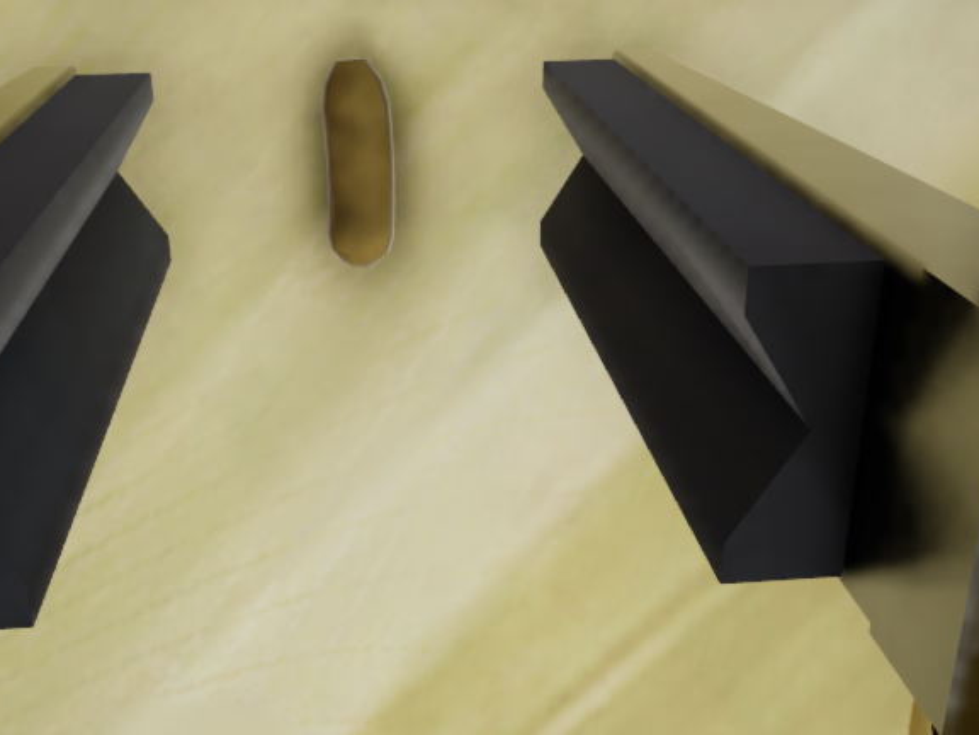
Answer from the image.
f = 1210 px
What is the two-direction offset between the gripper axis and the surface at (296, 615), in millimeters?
Move 10 millimeters to the left and 70 millimeters down.
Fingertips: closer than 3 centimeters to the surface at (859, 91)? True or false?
false
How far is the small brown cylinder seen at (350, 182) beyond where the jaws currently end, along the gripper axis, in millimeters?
Close to 17 millimeters.
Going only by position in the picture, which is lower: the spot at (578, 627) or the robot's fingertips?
In the picture, the spot at (578, 627) appears lower than the robot's fingertips.
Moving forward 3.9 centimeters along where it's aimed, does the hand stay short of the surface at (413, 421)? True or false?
false
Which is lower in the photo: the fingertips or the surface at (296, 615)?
In the photo, the surface at (296, 615) appears lower than the fingertips.
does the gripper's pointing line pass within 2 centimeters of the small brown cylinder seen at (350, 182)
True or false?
true
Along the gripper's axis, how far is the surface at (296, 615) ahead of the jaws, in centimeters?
About 1.9 centimeters along the axis.
